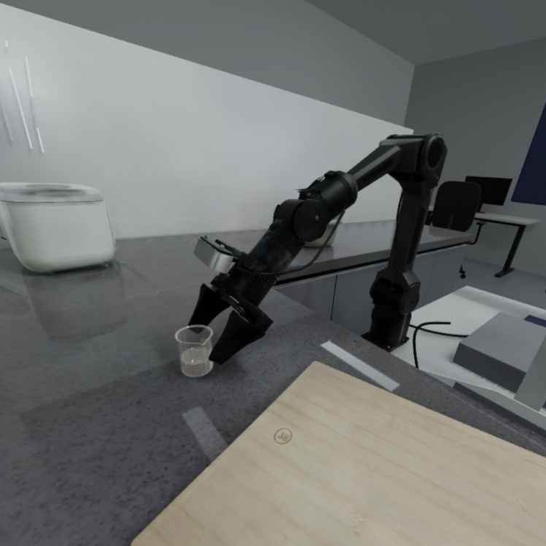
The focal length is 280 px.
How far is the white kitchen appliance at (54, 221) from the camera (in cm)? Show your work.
Real size ≈ 22.5 cm
Edge pixels: (48, 183), (62, 272)
Apparent size = √((62 - 48)² + (272 - 183)²) = 90 px
Depth = focal length × real size / apparent size = 280 × 22.5 / 90 = 70.0 cm
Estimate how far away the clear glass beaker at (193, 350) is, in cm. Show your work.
Real size ≈ 7.2 cm
Edge pixels: (193, 325), (194, 376)
Apparent size = √((194 - 193)² + (376 - 325)²) = 51 px
Depth = focal length × real size / apparent size = 280 × 7.2 / 51 = 39.5 cm
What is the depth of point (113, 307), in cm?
56.1
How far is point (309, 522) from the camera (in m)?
0.225
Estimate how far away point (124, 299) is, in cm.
59.7
